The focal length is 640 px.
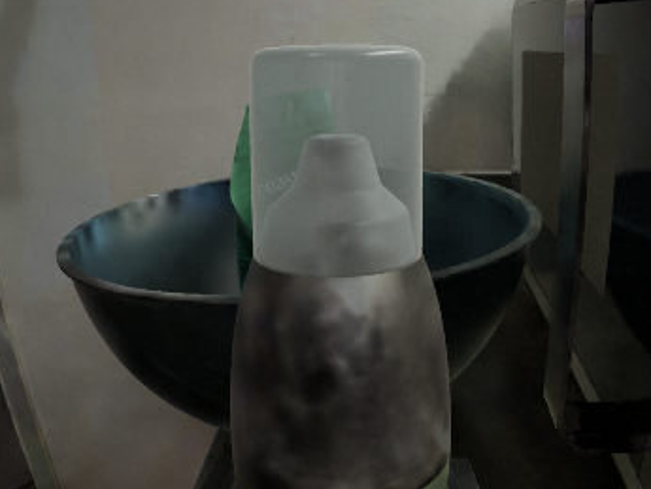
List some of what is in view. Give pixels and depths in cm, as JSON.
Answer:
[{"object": "bottle", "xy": [383, 450], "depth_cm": 11.9}]

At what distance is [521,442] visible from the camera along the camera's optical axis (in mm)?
350

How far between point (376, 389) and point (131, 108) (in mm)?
592

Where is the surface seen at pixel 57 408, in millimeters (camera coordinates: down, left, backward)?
(209, 357, -769)

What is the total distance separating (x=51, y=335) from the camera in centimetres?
73.5

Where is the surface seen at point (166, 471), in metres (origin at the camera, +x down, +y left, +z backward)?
(0.293, 0.212, -0.780)

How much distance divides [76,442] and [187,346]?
615mm

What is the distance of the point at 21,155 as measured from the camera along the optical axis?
668mm

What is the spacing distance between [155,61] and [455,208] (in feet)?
1.152

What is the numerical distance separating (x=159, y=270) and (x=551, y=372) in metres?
0.313

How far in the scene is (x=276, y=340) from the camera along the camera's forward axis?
0.119 meters

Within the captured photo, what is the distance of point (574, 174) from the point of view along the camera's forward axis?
0.732 feet

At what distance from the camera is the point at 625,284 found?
266 millimetres

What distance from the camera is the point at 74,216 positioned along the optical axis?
684 mm

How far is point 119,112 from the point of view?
0.643 meters
